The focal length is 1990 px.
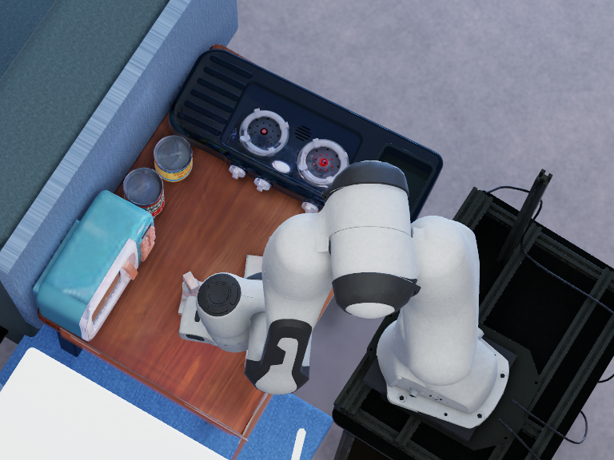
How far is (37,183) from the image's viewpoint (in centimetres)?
311.8

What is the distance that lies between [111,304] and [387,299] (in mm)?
805

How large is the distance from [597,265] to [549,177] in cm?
45.4

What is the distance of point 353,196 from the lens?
2703 millimetres

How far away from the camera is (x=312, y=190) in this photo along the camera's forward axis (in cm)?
340.9

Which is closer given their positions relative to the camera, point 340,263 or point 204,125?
point 340,263

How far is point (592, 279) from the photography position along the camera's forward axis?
136.55 inches

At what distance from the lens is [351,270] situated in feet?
8.770

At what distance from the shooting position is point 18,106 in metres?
3.154

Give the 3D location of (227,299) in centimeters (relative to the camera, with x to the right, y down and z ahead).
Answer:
(-12.1, 10.6, 301.8)

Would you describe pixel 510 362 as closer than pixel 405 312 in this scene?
No

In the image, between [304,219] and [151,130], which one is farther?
[151,130]

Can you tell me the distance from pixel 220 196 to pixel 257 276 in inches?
15.52

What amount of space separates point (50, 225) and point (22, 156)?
11.8 cm

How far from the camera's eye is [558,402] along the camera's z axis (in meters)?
3.398

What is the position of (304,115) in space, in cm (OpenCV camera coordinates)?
(-0.5, -19.9, 345.3)

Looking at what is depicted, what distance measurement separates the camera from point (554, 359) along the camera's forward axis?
133.27 inches
